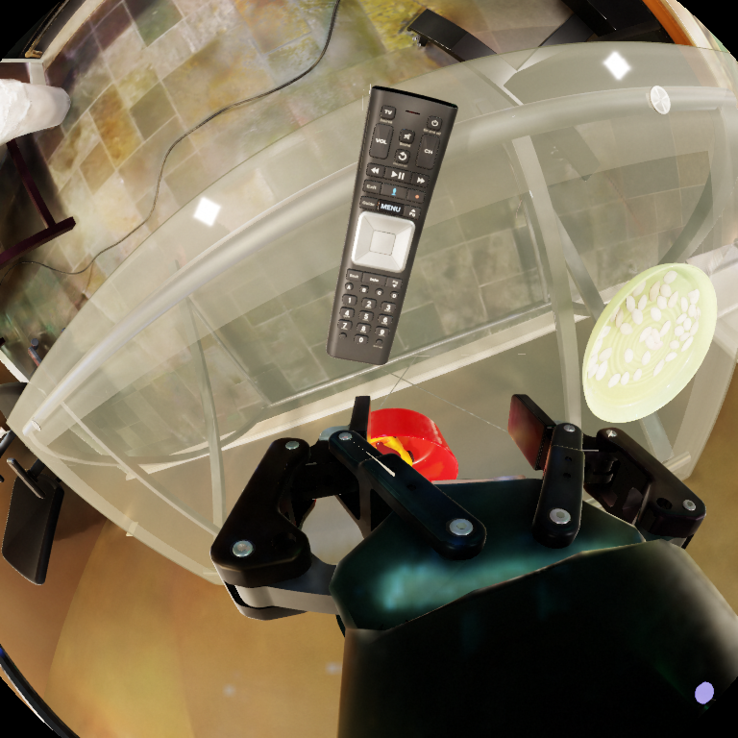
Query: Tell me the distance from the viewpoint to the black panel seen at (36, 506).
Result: about 85.9 cm
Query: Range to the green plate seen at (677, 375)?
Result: about 26.4 cm
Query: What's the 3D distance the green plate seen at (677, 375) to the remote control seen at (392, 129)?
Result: about 38.8 cm
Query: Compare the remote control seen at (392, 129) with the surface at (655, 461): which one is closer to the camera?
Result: the surface at (655, 461)
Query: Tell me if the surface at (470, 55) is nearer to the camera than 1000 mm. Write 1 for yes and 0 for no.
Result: 1
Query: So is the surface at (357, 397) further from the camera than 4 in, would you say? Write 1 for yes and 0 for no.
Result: 1
